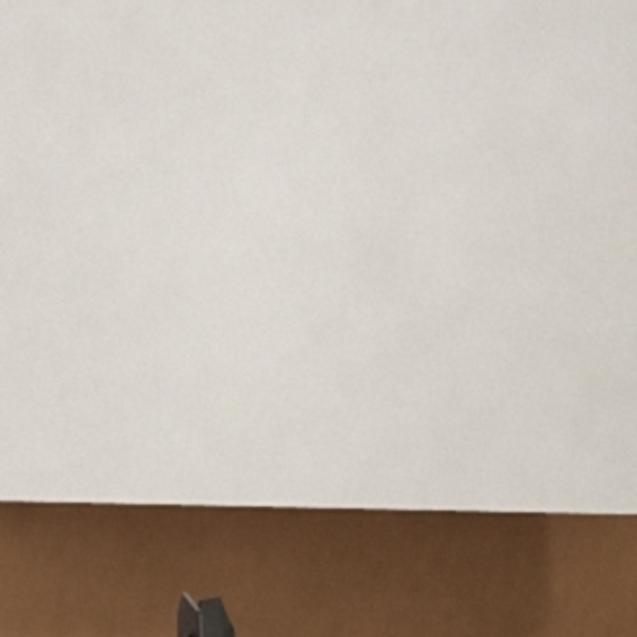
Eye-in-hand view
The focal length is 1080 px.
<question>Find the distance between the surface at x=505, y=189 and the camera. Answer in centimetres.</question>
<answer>14.7 centimetres</answer>
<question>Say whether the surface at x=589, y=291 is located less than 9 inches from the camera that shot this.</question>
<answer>yep</answer>
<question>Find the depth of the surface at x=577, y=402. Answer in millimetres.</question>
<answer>143 millimetres</answer>
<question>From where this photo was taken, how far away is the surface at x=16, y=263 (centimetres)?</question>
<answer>15.7 centimetres</answer>
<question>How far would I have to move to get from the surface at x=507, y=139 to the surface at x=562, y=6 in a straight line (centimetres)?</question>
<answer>1.8 centimetres</answer>
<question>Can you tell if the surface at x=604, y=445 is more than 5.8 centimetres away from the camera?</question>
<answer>yep</answer>
